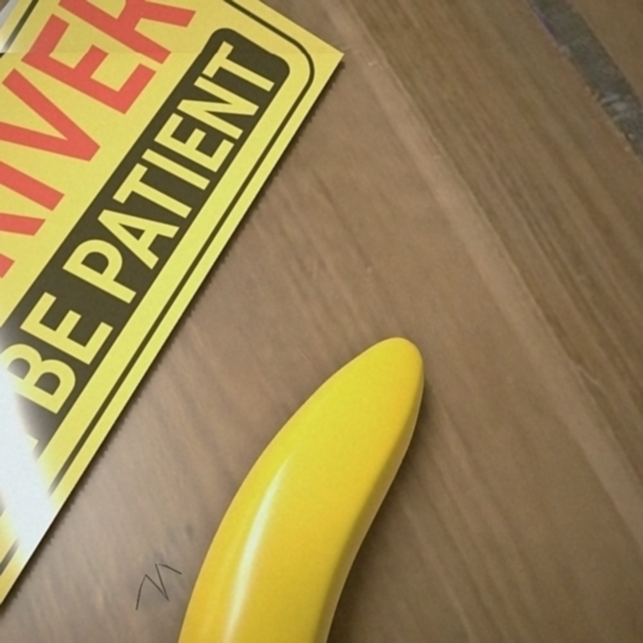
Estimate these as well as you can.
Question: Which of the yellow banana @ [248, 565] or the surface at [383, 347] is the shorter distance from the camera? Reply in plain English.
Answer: Pretty sure it's the yellow banana @ [248, 565].

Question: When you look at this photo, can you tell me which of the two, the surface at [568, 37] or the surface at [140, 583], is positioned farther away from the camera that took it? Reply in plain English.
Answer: That would be the surface at [568, 37].

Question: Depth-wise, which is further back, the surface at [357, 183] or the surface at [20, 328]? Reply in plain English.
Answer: The surface at [357, 183], by depth.

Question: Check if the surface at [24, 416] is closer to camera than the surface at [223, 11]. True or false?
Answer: True

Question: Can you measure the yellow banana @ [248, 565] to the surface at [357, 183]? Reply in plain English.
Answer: Just about 12.9 centimetres.

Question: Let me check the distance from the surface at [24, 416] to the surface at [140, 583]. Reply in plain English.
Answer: It comes to 5.5 centimetres.

